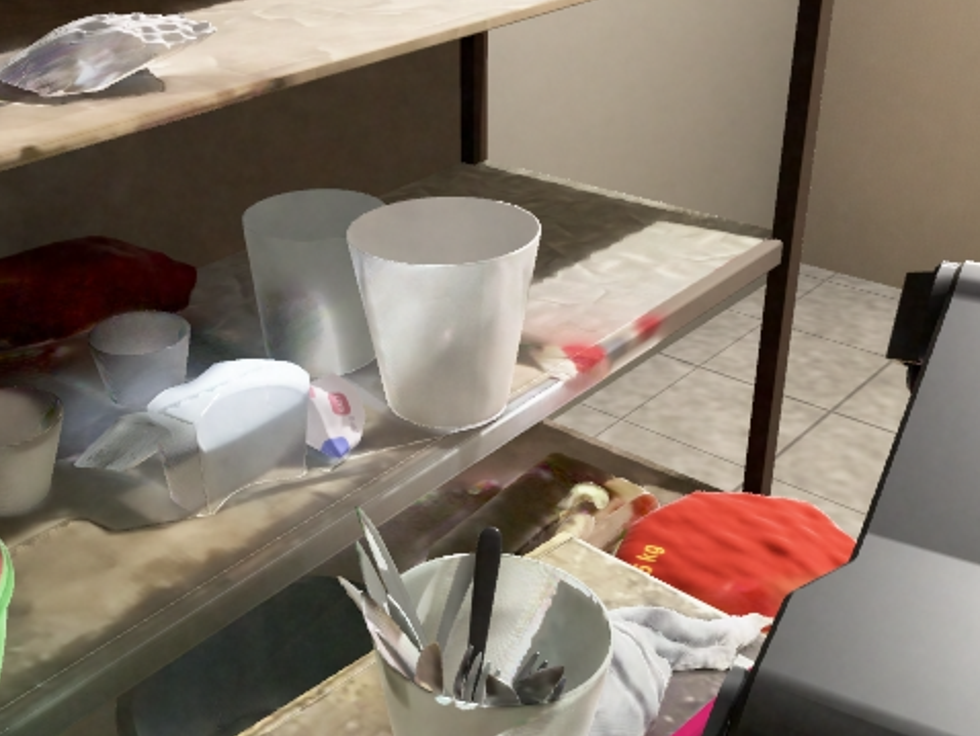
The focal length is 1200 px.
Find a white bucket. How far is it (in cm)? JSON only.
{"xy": [429, 353], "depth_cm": 115.6}
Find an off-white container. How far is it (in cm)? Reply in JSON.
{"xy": [1, 431], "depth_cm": 115.6}
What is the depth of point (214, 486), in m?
1.10
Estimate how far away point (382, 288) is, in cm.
113.9
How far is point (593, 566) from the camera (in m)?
0.81
